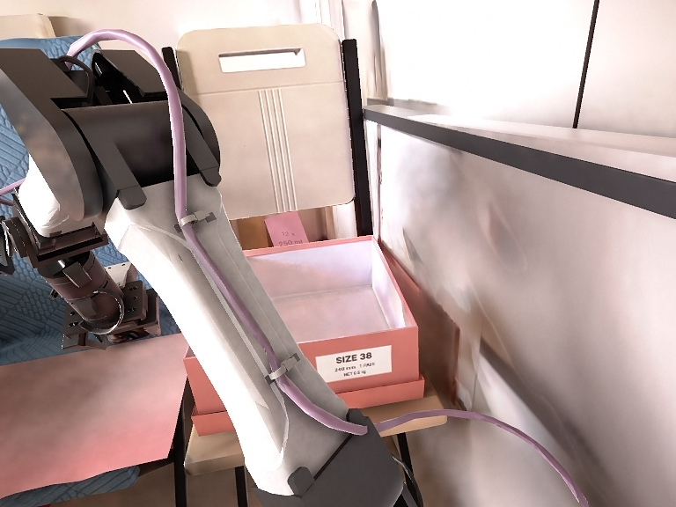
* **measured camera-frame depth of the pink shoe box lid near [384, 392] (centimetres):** 49.6
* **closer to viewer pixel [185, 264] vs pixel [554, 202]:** pixel [185, 264]
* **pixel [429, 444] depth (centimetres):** 67.2
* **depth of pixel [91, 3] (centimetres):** 130.1
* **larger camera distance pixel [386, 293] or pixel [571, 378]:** pixel [386, 293]
